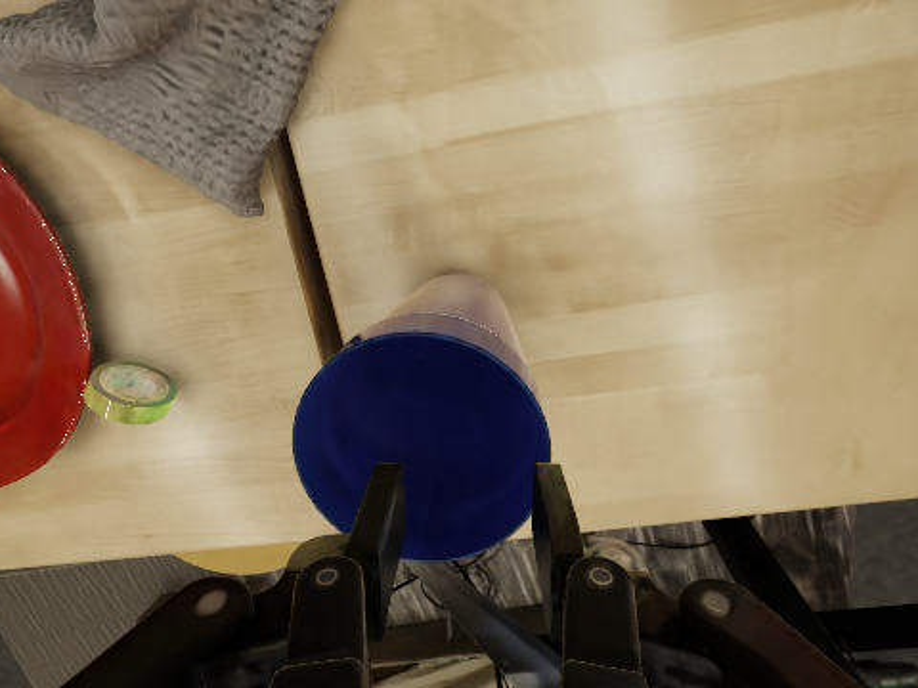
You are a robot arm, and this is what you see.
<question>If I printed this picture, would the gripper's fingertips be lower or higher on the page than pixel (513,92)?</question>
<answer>lower</answer>
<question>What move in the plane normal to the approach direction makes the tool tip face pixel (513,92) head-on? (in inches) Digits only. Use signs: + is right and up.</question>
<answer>[0.9, 4.8]</answer>
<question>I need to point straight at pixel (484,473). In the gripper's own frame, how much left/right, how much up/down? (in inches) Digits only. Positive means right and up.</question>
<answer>[0.2, -1.6]</answer>
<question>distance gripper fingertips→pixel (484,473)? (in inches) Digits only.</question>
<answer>3.4</answer>
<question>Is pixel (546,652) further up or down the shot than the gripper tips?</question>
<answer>down</answer>
